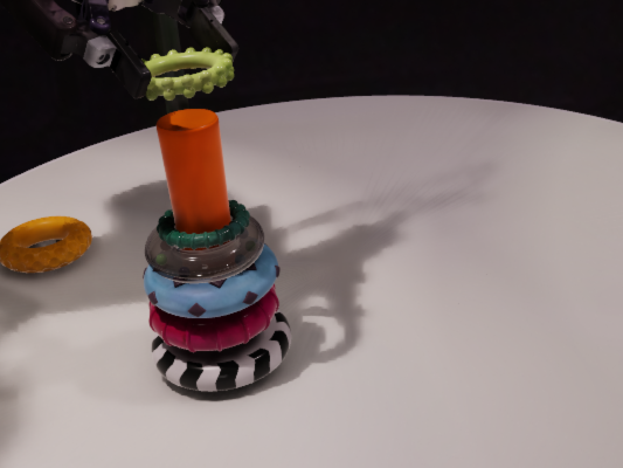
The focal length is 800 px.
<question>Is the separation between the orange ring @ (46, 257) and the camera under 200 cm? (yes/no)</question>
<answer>Yes</answer>
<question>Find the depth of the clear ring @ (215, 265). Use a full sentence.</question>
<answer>Seen from the camera, the clear ring @ (215, 265) lies at a depth of 52.8 cm.</answer>
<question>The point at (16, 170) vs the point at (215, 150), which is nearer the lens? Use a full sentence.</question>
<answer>Comparing the point at (16, 170) and the point at (215, 150), the smaller distance from the camera belongs to the point at (215, 150).</answer>
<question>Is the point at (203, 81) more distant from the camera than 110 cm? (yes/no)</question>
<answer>No</answer>
